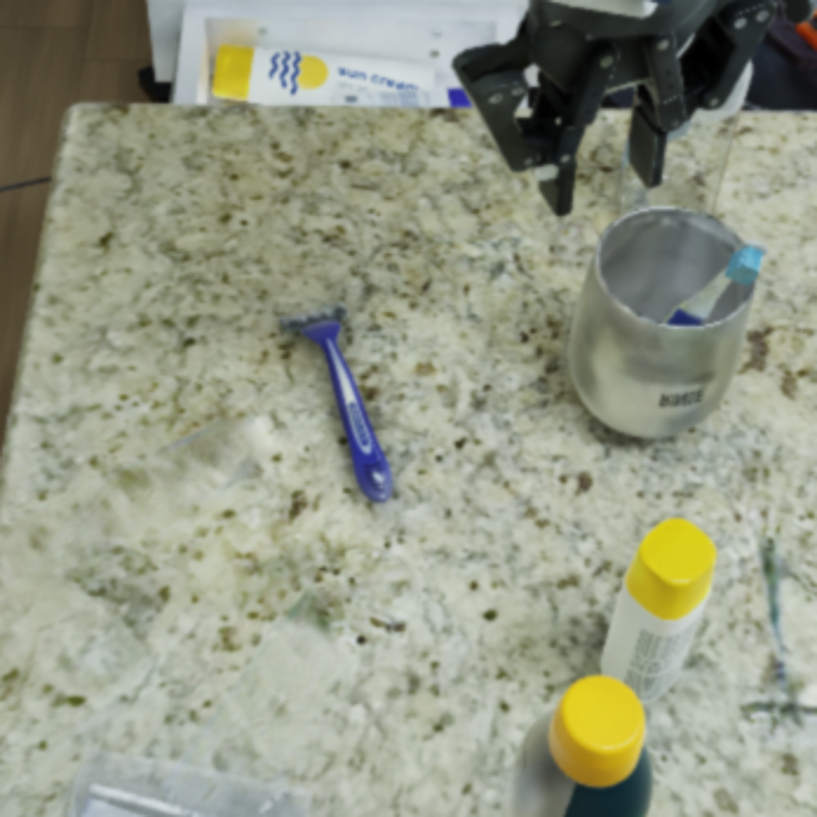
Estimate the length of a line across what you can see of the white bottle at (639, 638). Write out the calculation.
Actual size ≈ 3.6 cm
Edge pixels: (608, 630), (687, 652)
Apparent size = √((687 − 608)² + (652 − 630)²) = 82 px
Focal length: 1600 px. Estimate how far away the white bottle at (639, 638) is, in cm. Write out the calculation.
Distance from the camera = focal length × actual size ÷ apparent size = 1600 × 3.6 ÷ 82 = 70.2 cm
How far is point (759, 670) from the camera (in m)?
0.766
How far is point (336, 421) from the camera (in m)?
0.861
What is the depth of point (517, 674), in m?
0.766
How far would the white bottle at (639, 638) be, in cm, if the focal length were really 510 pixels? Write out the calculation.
Distance from the camera = focal length × actual size ÷ apparent size = 510 × 3.6 ÷ 82 = 22.4 cm
